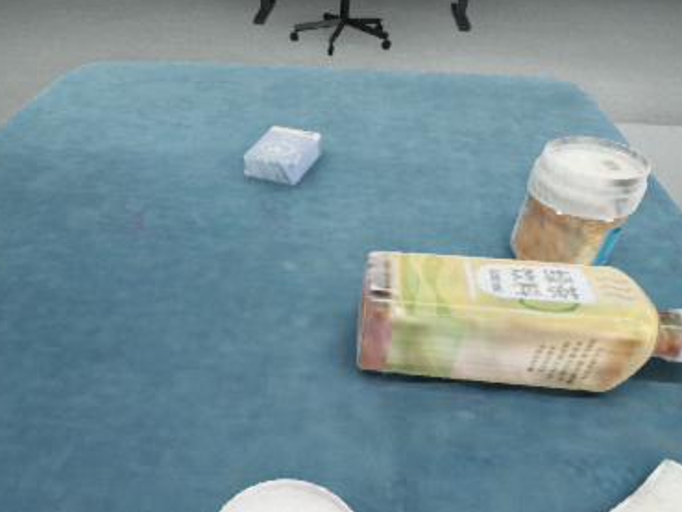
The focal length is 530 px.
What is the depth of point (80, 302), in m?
0.38
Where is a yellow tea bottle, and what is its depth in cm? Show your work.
Location: (468, 331)
Edge pixels: (524, 384), (534, 261)
Size in pixels = sqrt((534 - 524)^2 + (384 - 261)^2) = 123 px
Real size: about 7.2 cm
Distance = focal length * real size / size in pixels = 530 * 7.2 / 123 = 31.0 cm
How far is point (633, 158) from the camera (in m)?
0.37
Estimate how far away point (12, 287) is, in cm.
39.3
